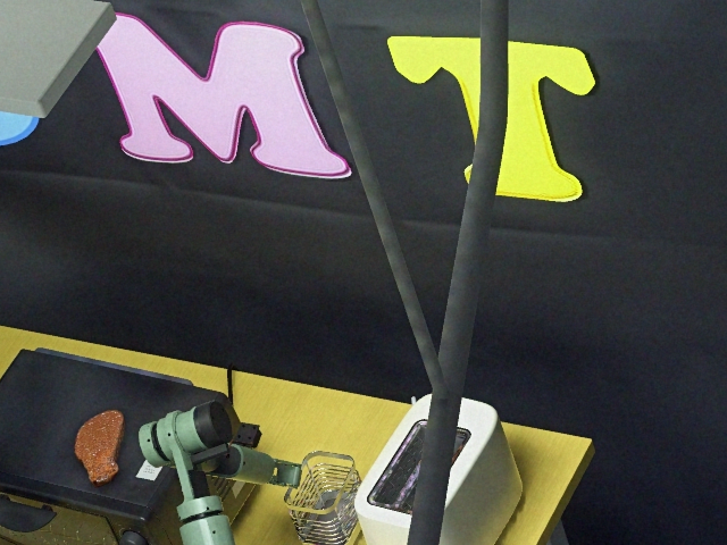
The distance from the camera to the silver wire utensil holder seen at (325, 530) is four hundred thirty-seven centimetres.
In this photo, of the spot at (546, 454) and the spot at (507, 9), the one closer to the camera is the spot at (507, 9).
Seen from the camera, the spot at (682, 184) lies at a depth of four hundred twenty-eight centimetres.
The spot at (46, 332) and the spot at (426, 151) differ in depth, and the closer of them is the spot at (426, 151).
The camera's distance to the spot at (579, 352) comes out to four hundred sixty-four centimetres.
